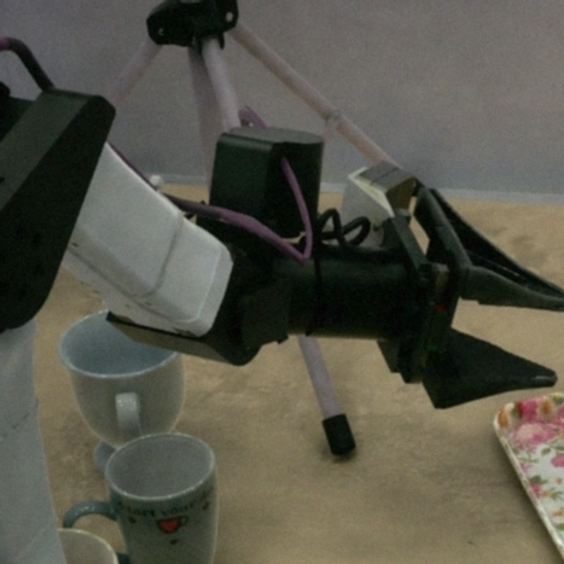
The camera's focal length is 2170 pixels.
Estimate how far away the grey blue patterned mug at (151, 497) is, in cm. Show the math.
True span ≈ 8.6 cm
Endpoints: (106, 464), (215, 545)
Span in pixels = √((215 - 106)² + (545 - 464)²) = 136 px
Depth = focal length × true span / span in pixels = 2170 × 8.6 / 136 = 137.2 cm
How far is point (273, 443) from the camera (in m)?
1.509
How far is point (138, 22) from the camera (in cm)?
178.8
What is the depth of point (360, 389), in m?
1.557
